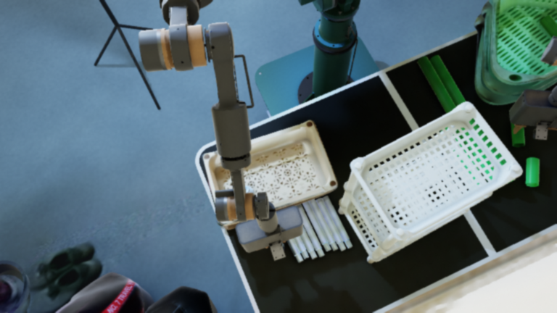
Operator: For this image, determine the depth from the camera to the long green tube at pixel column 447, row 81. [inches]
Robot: 50.6
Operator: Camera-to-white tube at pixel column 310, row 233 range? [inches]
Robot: 45.8
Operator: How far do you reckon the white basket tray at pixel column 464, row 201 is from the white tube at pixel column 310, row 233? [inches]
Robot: 16.7
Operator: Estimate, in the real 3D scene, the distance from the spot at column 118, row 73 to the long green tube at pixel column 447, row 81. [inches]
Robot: 63.5
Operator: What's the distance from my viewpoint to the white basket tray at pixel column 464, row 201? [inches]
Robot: 33.6
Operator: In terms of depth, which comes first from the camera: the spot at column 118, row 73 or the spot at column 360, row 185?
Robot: spot at column 360, row 185
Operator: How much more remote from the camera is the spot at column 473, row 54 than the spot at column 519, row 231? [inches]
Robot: 7.3
